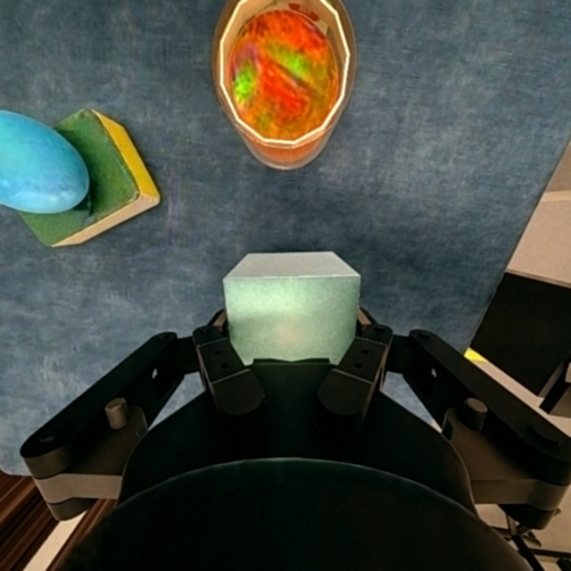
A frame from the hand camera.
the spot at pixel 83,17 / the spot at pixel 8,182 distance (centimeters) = 16
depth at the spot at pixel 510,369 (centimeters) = 31
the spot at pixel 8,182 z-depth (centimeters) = 13
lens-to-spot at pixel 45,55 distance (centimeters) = 18
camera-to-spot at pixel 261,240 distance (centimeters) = 22
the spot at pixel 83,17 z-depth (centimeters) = 17
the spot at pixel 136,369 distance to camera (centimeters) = 8
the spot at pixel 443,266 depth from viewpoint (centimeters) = 22
